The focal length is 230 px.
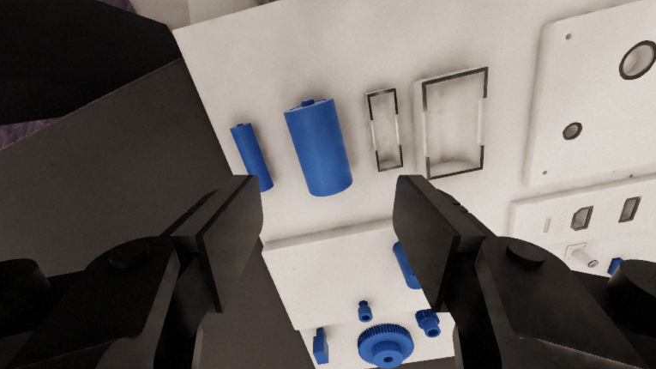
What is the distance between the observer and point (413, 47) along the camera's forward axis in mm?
149

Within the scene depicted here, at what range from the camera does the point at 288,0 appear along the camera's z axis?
0.452ft

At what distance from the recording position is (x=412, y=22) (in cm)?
14.3

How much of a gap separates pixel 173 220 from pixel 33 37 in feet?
1.048

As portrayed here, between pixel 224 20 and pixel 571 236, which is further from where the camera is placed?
pixel 571 236

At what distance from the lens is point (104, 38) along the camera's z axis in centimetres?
38.4

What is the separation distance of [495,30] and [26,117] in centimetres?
59.2

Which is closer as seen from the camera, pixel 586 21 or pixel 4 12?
pixel 586 21

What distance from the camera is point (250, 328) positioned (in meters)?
0.268

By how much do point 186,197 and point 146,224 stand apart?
0.050 metres

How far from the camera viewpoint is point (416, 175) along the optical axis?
76 mm

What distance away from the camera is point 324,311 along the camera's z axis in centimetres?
22.8

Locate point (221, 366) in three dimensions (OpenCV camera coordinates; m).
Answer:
(-0.137, 0.235, 0.298)

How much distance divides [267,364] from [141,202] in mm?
250

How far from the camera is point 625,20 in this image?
13.7 centimetres

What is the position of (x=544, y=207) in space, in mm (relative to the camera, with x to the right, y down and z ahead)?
(177, 18, 189)

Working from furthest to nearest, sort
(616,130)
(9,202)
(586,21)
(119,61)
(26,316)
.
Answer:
(119,61) → (9,202) → (616,130) → (586,21) → (26,316)
